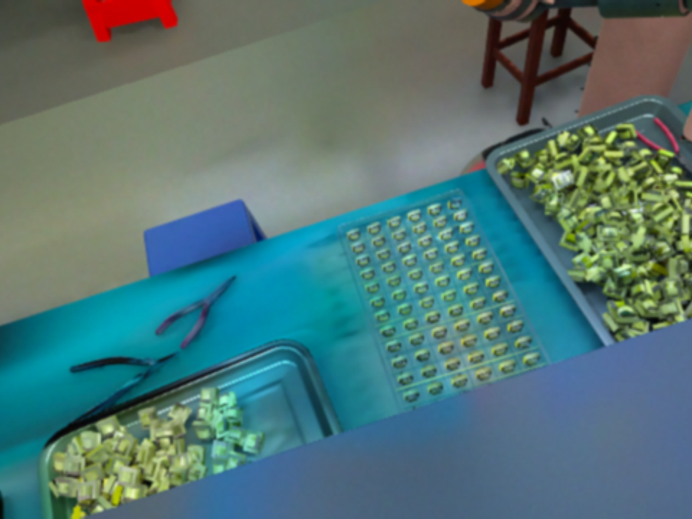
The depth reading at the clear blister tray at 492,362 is 768mm.
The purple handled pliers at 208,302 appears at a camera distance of 871mm.
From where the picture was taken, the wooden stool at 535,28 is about 1647mm away.
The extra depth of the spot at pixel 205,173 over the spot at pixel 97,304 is 1096mm.
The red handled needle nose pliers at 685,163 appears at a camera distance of 898mm.
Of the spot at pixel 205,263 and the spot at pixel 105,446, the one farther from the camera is the spot at pixel 205,263.
